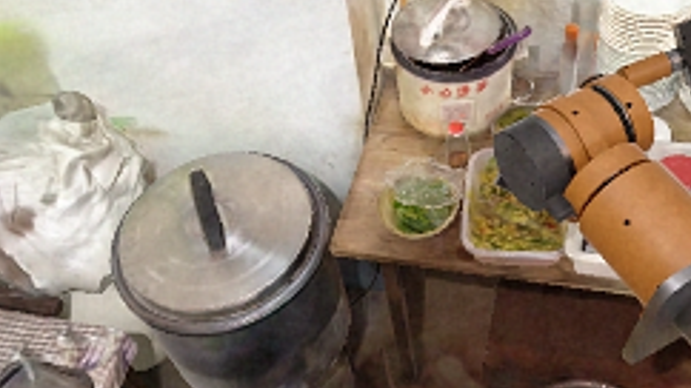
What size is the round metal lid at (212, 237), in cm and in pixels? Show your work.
True size ≈ 44.2 cm
Endpoints: (128, 279), (305, 191)
Size in pixels = √((305 − 128)² + (279 − 191)²) = 198 px
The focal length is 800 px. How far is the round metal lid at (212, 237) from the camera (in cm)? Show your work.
Depth = focal length × true size ÷ size in pixels = 800 × 44.2 ÷ 198 = 178.6 cm
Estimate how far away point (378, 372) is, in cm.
237.8
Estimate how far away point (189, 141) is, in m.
2.170
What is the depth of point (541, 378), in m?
2.177
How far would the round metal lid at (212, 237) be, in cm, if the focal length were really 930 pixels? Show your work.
Depth = focal length × true size ÷ size in pixels = 930 × 44.2 ÷ 198 = 207.6 cm
